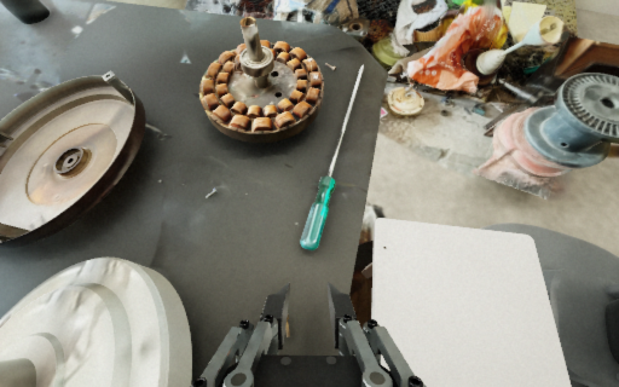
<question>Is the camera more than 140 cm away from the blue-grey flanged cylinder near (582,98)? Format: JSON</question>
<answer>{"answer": false}</answer>
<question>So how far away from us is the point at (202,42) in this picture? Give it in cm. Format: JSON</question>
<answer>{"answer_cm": 38.3}</answer>
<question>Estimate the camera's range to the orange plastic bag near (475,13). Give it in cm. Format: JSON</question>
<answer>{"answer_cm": 110.5}</answer>
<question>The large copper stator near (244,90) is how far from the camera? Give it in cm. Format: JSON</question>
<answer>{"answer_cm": 28.5}</answer>
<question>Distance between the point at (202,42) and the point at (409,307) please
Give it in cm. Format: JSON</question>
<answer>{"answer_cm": 53.8}</answer>
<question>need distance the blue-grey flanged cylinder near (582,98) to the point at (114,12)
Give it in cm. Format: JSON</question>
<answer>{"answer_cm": 126.7}</answer>
